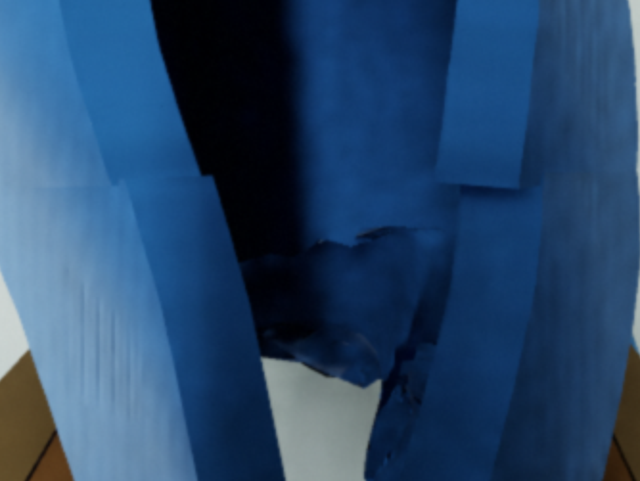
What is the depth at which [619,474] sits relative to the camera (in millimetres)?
50

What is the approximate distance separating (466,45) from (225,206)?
28 millimetres

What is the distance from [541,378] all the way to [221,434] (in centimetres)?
1.4

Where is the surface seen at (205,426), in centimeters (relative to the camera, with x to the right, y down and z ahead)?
(-0.4, 0.7, 3.2)

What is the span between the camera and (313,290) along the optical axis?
60 mm

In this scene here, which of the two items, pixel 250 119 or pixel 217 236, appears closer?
pixel 217 236

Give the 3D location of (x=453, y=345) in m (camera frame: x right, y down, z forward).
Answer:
(0.005, 0.004, 0.036)

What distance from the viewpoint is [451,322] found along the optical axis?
3.6 centimetres

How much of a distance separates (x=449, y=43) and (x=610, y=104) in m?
0.012

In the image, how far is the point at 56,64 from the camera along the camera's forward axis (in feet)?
0.095

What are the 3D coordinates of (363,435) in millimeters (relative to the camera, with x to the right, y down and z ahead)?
(5, 22, 99)

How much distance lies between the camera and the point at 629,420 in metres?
0.054

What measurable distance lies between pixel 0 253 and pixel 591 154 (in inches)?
0.95

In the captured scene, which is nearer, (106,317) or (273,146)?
(106,317)

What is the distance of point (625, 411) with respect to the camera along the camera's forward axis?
56 millimetres

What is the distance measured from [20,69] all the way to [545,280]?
0.071 ft

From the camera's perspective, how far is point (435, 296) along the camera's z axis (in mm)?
53

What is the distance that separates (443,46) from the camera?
1.86 inches

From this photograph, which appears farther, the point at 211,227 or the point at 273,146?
the point at 273,146

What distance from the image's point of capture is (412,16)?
0.156 ft
